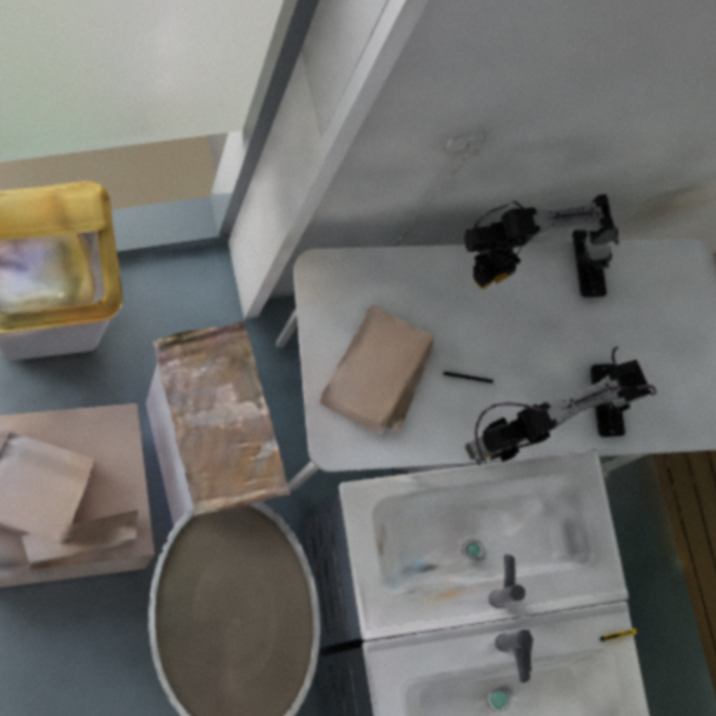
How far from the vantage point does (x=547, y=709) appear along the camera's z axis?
143.80 inches

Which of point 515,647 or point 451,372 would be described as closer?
point 515,647

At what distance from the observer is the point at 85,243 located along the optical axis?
3869mm

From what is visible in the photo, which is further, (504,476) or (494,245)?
(504,476)

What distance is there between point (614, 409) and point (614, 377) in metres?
0.442

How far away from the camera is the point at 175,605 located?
367.0cm

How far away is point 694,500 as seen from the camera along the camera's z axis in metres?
4.660

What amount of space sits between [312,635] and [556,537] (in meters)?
0.707

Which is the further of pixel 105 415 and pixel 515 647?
pixel 105 415

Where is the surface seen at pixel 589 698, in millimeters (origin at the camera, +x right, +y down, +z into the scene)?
(603, 890, 3637)

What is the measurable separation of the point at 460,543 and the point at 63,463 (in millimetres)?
1083

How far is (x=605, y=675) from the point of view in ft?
11.844

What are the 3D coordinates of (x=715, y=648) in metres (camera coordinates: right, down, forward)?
(1.156, 0.941, 4.533)

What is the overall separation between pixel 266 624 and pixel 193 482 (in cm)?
45.4

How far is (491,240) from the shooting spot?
3399 millimetres

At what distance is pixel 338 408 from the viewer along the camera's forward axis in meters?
3.603

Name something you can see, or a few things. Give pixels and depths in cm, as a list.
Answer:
- large round container [255, 599]: 371.8 cm
- white sink [449, 572]: 367.4 cm
- tall box [229, 467]: 360.1 cm
- brown cardboard box [387, 387]: 359.9 cm

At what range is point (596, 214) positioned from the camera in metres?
3.402
